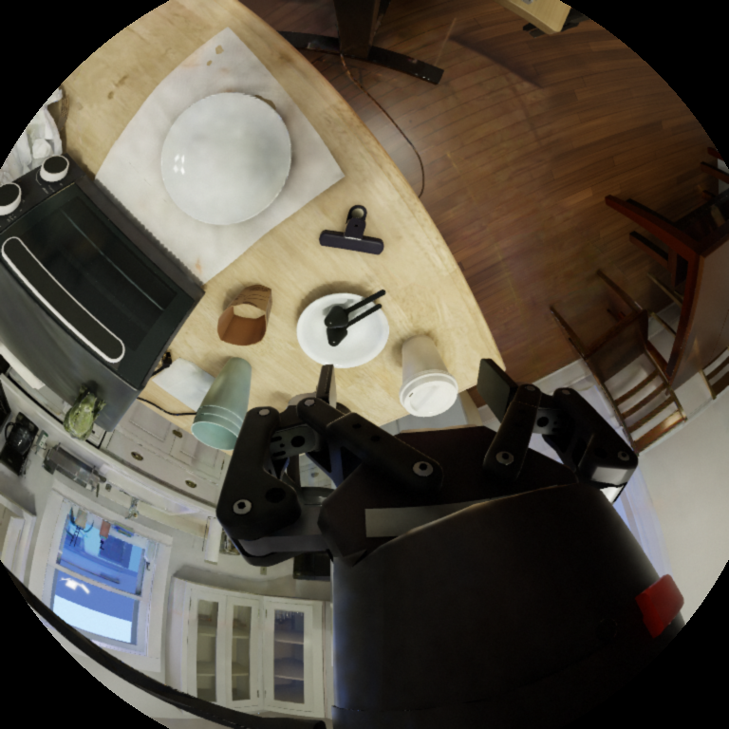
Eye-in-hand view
### Tell me the distance from the viewpoint to the white lid located at (425,387). [centimetres]
~39.9 centimeters

### Check whether the distance from the camera to the chair located at (611,348) exceeds 50 centimeters. Answer yes or no.
yes

### What's the z-distance of the brown coffee sleeve located at (257,293) from the camera in centimetres?
~37.5 centimeters

### Taking depth into account, what's the distance between point (569,297) and the white plate located at (243,150) in centimetres?
~185.4 centimeters

